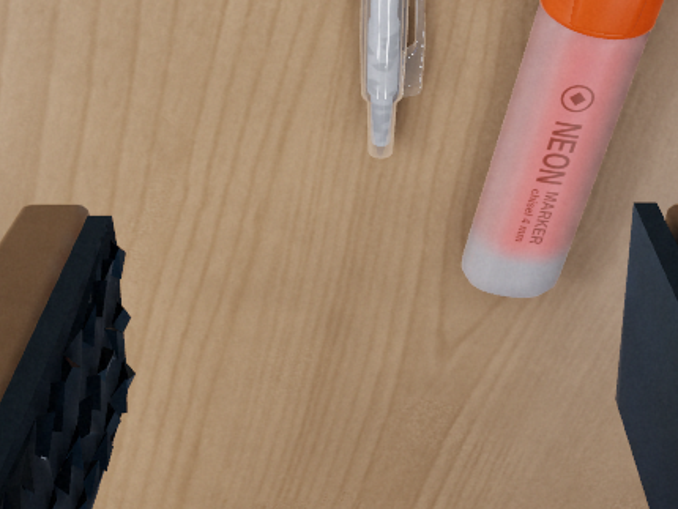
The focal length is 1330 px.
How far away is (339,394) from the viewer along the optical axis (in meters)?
0.361

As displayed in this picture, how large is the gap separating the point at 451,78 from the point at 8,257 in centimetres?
19.8

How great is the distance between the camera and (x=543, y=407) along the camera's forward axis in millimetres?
363

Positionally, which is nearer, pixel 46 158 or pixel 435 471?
pixel 46 158

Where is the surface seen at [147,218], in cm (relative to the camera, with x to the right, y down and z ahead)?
(-4.6, -0.9, 32.1)

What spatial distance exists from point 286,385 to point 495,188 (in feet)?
0.304

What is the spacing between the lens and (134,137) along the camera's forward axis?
12.04 inches

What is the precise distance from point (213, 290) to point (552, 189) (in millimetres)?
92

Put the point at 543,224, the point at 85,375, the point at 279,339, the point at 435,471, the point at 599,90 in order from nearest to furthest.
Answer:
the point at 85,375, the point at 599,90, the point at 543,224, the point at 279,339, the point at 435,471

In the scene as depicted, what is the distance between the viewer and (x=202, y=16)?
0.933 feet

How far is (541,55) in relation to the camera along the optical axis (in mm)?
275

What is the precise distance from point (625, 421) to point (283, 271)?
218 mm

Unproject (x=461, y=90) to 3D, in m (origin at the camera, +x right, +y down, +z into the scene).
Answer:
(0.027, -0.037, 0.296)

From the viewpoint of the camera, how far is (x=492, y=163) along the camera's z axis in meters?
0.298

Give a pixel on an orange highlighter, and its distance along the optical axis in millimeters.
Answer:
[557,112], 281 millimeters

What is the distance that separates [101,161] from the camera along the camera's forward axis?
310mm

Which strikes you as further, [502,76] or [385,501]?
[385,501]

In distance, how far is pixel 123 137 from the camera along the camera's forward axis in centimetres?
30.6
